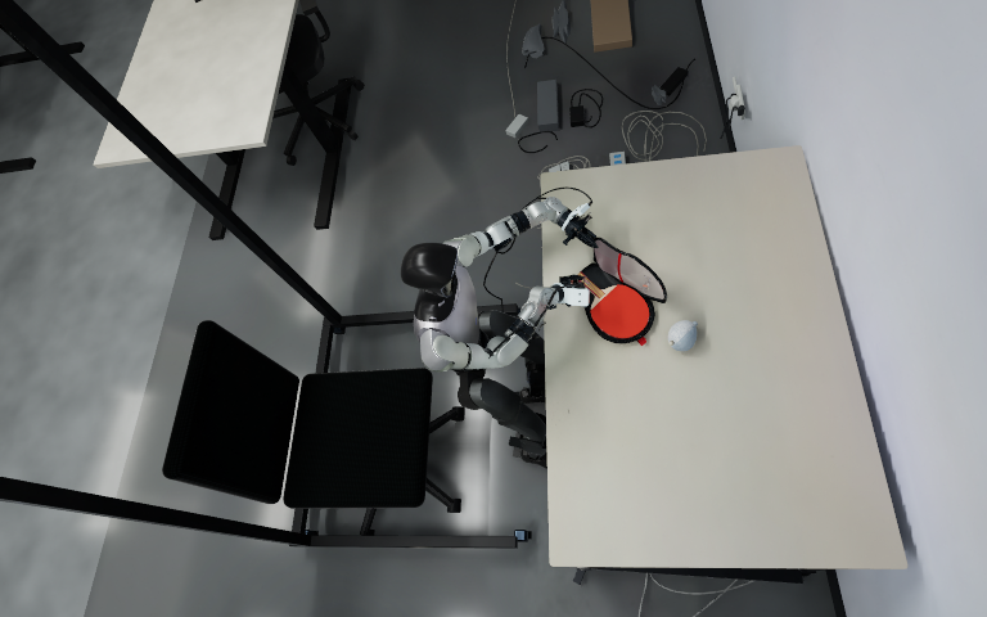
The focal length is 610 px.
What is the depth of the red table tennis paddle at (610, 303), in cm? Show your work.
Actual size ≈ 14.2 cm
Endpoints: (602, 330), (616, 285)
Size in pixels = √((616 - 602)² + (330 - 285)²) = 47 px
Distance = focal length · actual size / size in pixels = 610 · 14.2 / 47 = 184.3 cm
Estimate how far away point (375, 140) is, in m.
3.299
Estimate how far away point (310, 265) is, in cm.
303.4
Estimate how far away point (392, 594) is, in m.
2.300
